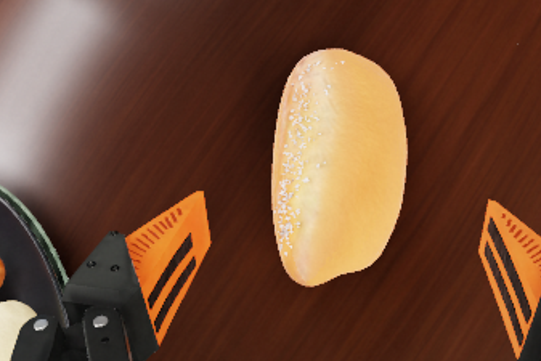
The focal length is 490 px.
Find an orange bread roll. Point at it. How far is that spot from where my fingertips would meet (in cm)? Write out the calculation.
Where the fingertips would meet: at (344, 212), depth ≈ 20.4 cm
Orange bread roll: at (341, 199), depth ≈ 23.7 cm
Ahead = object depth − fingertip depth = 23.7 − 20.4 = 3.3 cm
Right of the fingertips ≈ -0.1 cm
Down from the fingertips ≈ -0.3 cm
Straight-line distance = √(ahead² + right² + down²) = √(3.3² + (-0.1)² + (-0.3)²) = 3.3 cm
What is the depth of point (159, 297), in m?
0.151
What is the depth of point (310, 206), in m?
0.234
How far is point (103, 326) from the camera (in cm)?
12.0
